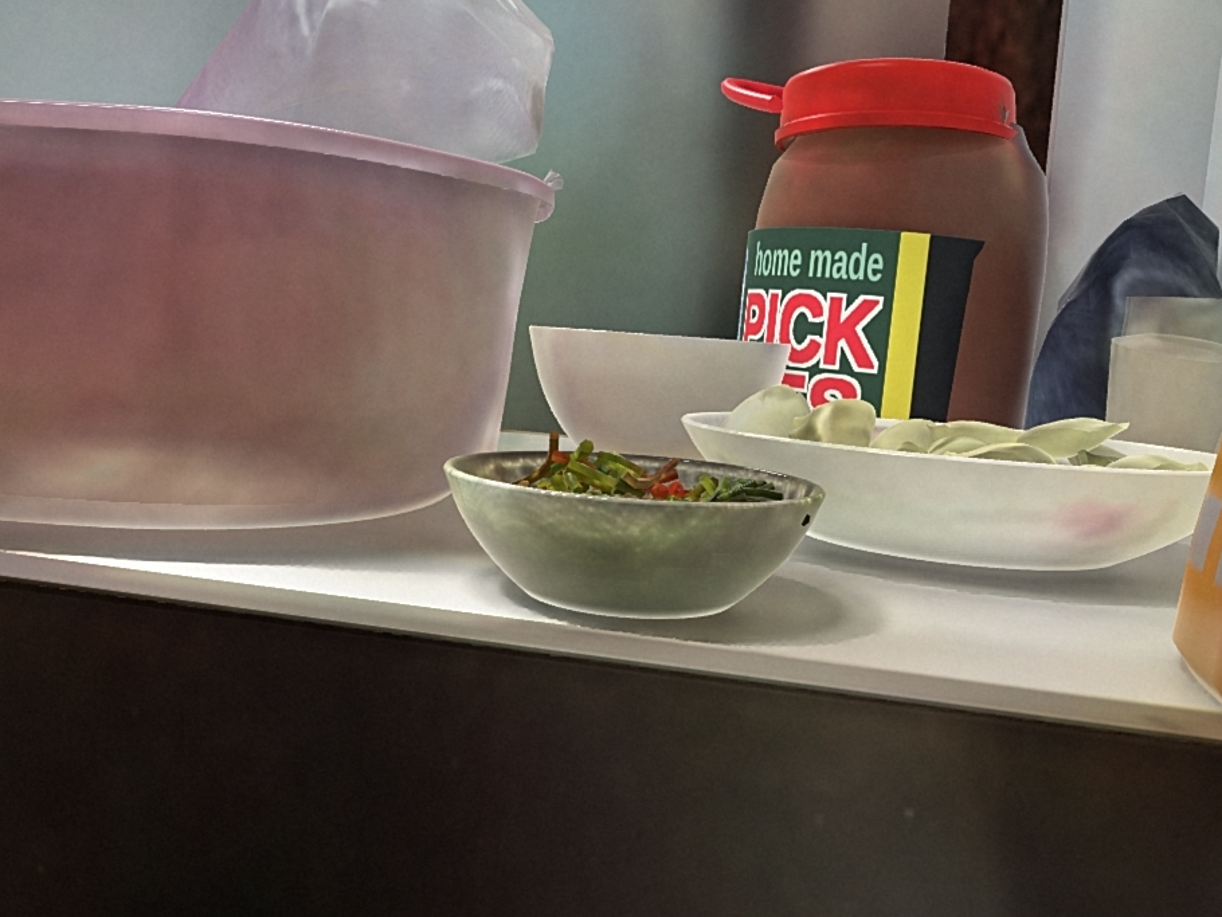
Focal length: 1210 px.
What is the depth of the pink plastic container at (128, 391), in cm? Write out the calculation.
Actual size ≈ 10.7 cm
Edge pixels: (131, 528), (156, 107)
Apparent size = √((156 − 131)² + (528 − 107)²) = 422 px
Distance = focal length × actual size / apparent size = 1210 × 10.7 / 422 = 30.7 cm
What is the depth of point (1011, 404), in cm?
62.4
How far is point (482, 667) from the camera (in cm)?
25.5
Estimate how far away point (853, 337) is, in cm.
60.2
